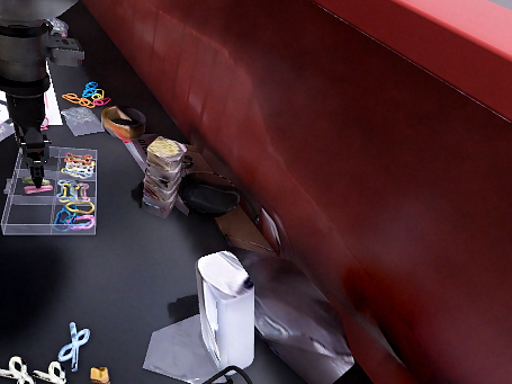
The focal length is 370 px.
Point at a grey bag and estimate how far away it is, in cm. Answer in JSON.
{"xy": [292, 330], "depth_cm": 50.4}
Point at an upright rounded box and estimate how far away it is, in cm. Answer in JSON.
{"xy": [219, 326], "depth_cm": 43.9}
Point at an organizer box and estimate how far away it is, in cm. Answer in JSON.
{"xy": [41, 207], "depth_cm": 62.3}
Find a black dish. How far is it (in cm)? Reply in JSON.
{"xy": [200, 186], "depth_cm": 74.9}
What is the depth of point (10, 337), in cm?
46.7
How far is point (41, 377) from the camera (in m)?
0.437
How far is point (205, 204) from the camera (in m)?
0.714
